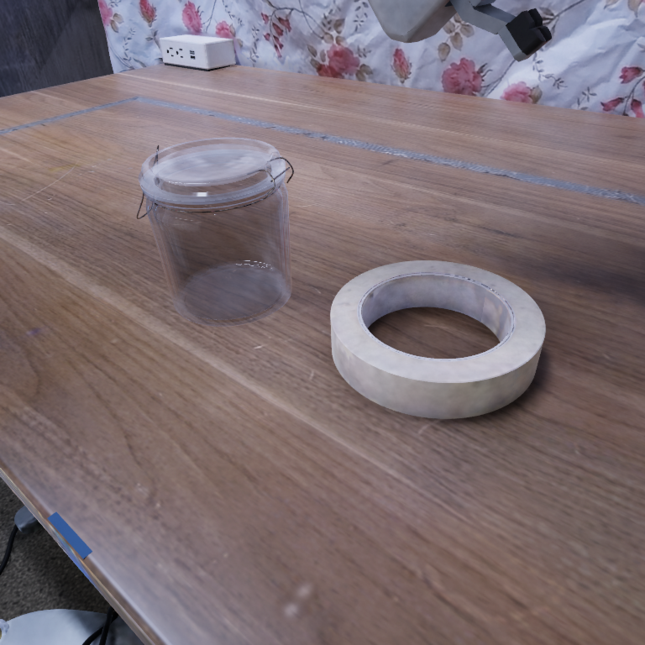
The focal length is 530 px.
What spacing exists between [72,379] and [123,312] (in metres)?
0.07

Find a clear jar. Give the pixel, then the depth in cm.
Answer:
(217,237), 28.4 cm

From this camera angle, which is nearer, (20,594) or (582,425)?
(582,425)

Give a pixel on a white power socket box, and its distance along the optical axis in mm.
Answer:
[211, 48], 968 mm

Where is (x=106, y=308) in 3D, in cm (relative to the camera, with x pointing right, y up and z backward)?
(-14.2, 0.9, -34.7)

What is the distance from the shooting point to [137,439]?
25.3cm

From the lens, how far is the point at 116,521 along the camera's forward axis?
217mm

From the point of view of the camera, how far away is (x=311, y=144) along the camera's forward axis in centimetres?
61.0

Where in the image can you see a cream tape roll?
(407, 377)

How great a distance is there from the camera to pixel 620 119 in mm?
639

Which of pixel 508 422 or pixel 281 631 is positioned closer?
pixel 281 631

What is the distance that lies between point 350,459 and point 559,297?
0.19 meters

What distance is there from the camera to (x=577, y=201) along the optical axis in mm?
454

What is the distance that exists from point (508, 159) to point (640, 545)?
43.3cm

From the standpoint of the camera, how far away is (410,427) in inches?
9.95

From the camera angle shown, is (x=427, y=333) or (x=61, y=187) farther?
(x=61, y=187)

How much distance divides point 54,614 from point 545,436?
0.71 meters

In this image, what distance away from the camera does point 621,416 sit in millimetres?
253

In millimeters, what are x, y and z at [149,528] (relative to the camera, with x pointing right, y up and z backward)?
(-70, -84, -214)

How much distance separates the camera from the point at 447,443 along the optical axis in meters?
0.24
